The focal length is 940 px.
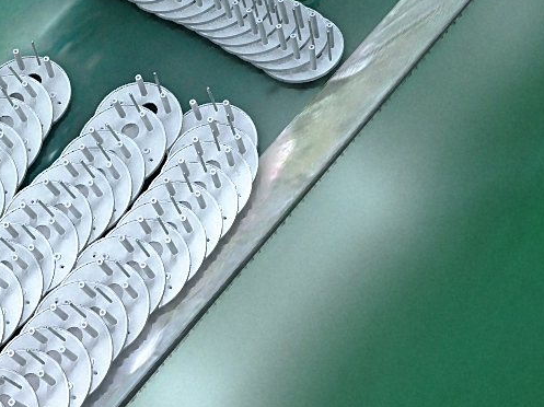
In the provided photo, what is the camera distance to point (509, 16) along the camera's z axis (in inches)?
29.10

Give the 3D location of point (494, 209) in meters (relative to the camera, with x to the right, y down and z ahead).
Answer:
(0.151, 0.004, 0.661)

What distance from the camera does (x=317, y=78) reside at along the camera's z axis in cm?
69.5

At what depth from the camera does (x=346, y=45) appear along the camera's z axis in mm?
720

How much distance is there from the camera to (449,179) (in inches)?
26.42

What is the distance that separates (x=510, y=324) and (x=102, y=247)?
0.885 feet

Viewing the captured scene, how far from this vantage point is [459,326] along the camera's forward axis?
2.036ft

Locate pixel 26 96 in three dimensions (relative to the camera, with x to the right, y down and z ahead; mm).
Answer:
(-180, -78, 678)

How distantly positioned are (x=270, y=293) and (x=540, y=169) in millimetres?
210

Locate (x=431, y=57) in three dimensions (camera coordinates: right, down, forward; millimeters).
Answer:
(120, -110, 721)

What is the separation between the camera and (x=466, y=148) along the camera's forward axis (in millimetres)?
683

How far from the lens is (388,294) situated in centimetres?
63.0

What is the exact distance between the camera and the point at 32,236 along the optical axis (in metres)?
0.620

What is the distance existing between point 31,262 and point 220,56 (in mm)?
216

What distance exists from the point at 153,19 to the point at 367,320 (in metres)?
0.290

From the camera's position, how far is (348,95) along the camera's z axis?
69.6cm
